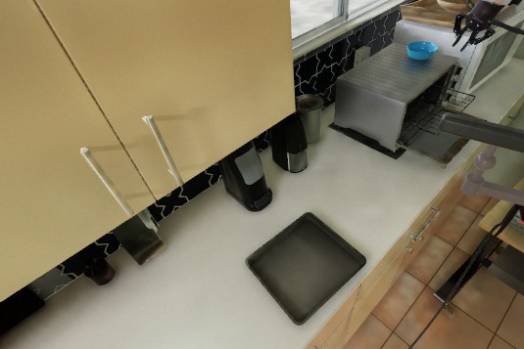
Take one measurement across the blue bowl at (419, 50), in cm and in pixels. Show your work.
Actual span ~ 12.5 cm
Edges: (407, 50), (436, 50)
Span in the image = 436 - 407 = 29 px
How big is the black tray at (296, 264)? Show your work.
Actual span ~ 28.5 cm
Edges: (270, 295), (337, 233)
Span in the image = sqrt((337 - 270)**2 + (295 - 233)**2) = 91 px
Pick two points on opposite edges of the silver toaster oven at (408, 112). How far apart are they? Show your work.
Actual span ~ 41.3 cm
Edges: (398, 158), (420, 59)
Span in the image = sqrt((420 - 398)**2 + (158 - 59)**2) = 101 px
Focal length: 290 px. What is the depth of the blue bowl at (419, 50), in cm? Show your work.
Distance = focal length * actual span / span in the image = 290 * 12.5 / 29 = 125.0 cm
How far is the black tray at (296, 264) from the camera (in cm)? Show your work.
Distance = focal length * actual span / span in the image = 290 * 28.5 / 91 = 90.8 cm
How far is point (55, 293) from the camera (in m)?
0.909
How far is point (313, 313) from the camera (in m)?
0.752
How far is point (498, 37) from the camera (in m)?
1.205
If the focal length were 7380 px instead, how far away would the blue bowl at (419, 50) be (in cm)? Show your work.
Distance = focal length * actual span / span in the image = 7380 * 12.5 / 29 = 3181.0 cm
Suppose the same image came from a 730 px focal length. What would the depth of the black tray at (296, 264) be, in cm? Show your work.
Distance = focal length * actual span / span in the image = 730 * 28.5 / 91 = 228.6 cm
